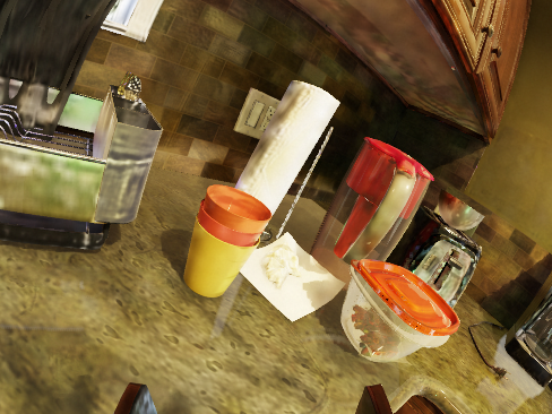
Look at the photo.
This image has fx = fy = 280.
Distance of the orange cup at column 247, row 216 from the lens in m? Tell me briefly. The depth is 0.34m.
What distance separates the spot at column 390, row 101 from the camera in m? Tell me briefly. I'd estimate 0.96m.
Of the white paper towel roll at column 316, row 104 and the steel bowl at column 469, row 218, which lies nearer to the camera? Tell me briefly. The white paper towel roll is closer.
The steel bowl at column 469, row 218 to the white paper towel roll at column 316, row 104, how far in m? Tell me briefly. Close to 0.40m.
What's the spatial distance between the spot at column 519, row 24 and the cabinet door at column 505, row 39 in m? Tell me briefly. approx 0.24m
